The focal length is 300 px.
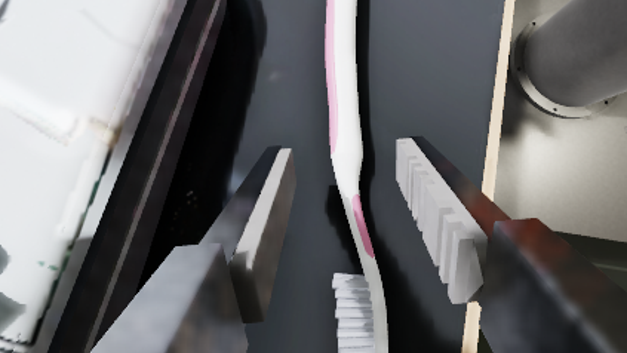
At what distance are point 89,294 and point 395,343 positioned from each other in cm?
9.1

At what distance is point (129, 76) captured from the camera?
0.082m

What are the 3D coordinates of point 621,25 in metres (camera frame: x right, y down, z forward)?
(0.351, -0.171, 0.283)

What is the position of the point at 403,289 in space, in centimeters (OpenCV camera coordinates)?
(3.3, 3.9, 10.5)

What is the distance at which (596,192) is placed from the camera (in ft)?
1.435

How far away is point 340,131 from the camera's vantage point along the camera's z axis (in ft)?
0.321

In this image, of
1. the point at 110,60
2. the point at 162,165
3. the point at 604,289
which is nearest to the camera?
the point at 604,289

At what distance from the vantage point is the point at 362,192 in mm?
109

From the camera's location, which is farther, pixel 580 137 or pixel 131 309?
pixel 580 137

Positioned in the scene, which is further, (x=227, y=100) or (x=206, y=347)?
(x=227, y=100)

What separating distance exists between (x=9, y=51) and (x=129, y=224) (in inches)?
2.07

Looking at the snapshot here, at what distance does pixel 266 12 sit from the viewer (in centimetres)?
11.7

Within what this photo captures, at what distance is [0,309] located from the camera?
0.075 m

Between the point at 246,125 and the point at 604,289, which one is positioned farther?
the point at 246,125

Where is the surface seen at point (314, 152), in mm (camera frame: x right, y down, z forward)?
(2, -10, 111)

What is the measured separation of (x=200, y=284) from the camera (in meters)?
0.034

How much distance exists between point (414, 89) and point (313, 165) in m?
0.048

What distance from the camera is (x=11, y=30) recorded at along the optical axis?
8.5 cm

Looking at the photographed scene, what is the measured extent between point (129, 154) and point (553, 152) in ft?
1.905

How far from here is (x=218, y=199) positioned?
11.4 cm

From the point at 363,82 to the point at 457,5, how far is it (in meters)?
0.051

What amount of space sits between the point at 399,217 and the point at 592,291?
0.081 metres

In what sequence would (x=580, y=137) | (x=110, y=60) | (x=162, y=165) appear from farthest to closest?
1. (x=580, y=137)
2. (x=162, y=165)
3. (x=110, y=60)
